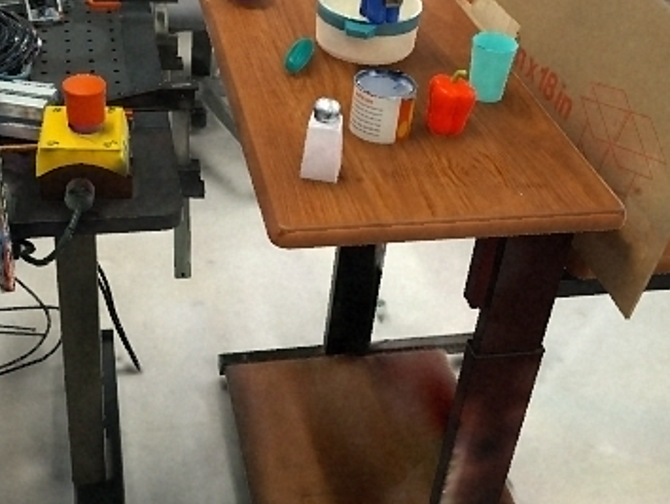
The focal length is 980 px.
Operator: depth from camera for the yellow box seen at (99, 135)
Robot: Close to 857 mm.
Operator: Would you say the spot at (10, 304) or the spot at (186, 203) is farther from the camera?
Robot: the spot at (10, 304)
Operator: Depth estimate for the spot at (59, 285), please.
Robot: The depth is 1206 mm.
